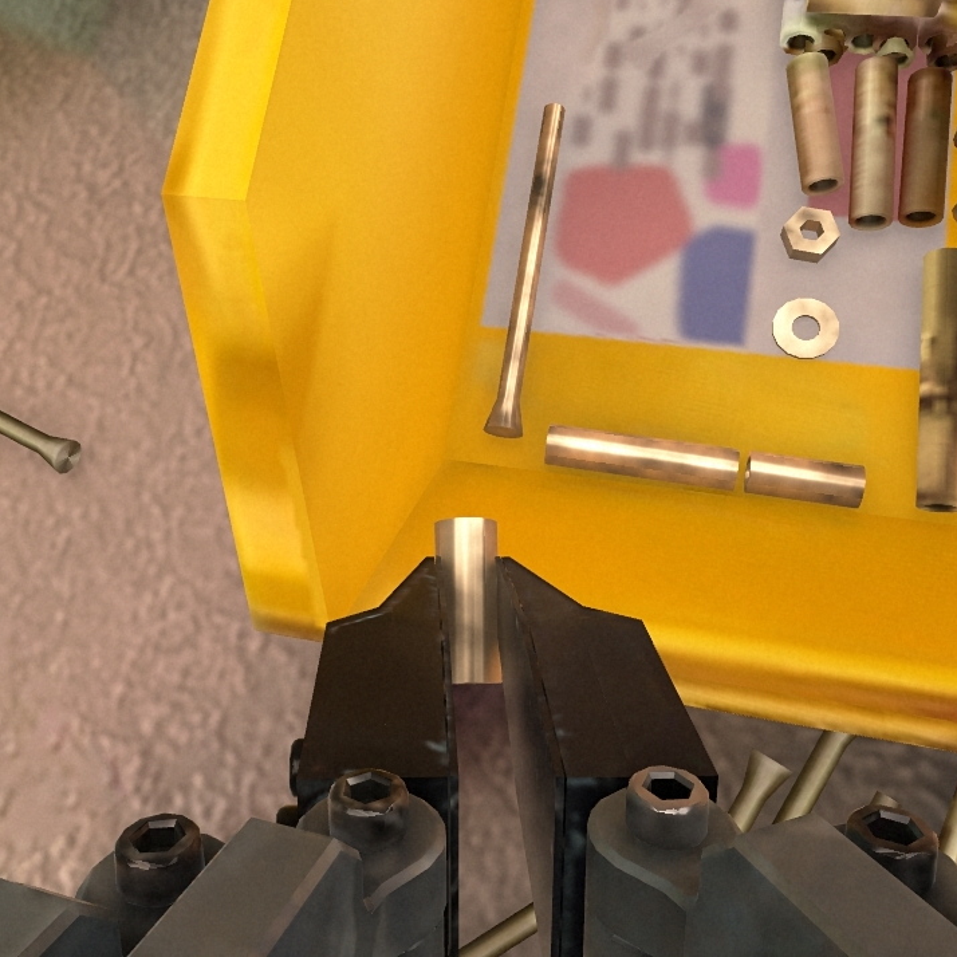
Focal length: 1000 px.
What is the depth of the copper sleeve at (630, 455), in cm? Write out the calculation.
Physical size: about 3.7 cm
Edges: (545, 444), (738, 470)
Size in pixels = sqrt((738 - 545)^2 + (470 - 444)^2) = 195 px
Distance = focal length * physical size / size in pixels = 1000 * 3.7 / 195 = 19.0 cm
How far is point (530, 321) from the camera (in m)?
0.210
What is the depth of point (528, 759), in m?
0.091
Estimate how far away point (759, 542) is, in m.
0.182
